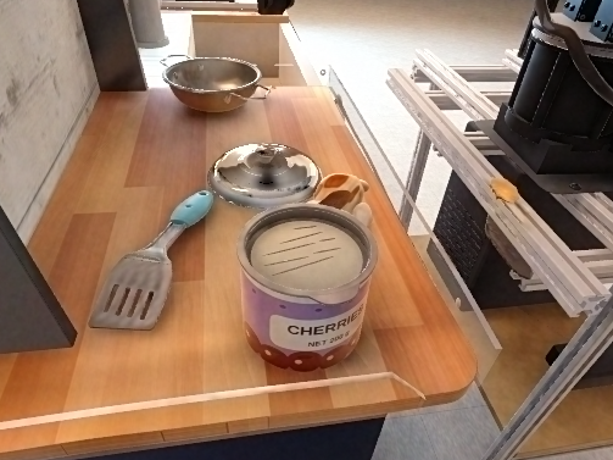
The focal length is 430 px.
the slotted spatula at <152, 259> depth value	23.4 centimeters.
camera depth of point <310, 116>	43.4 centimeters.
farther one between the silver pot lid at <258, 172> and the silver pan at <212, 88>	The silver pan.
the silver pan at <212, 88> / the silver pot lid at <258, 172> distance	19.6 centimeters.
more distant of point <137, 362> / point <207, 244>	Point <207, 244>.
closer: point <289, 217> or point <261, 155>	Point <289, 217>.
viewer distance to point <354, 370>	20.7 centimeters.
